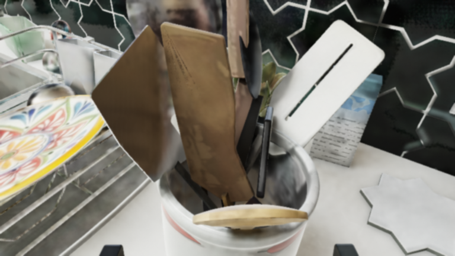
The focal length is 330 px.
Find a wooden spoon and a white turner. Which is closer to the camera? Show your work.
Wooden spoon: pixel (266, 213), depth ≈ 14.5 cm
White turner: pixel (290, 88), depth ≈ 34.0 cm
Comparison: 14.5 < 34.0
Closer to the camera: wooden spoon
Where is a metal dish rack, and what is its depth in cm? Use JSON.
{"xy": [89, 198], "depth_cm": 42.3}
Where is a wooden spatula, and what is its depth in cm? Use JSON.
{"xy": [201, 112], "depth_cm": 25.3}
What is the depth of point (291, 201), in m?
0.334
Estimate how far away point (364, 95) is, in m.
0.453
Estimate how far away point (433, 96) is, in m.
0.486
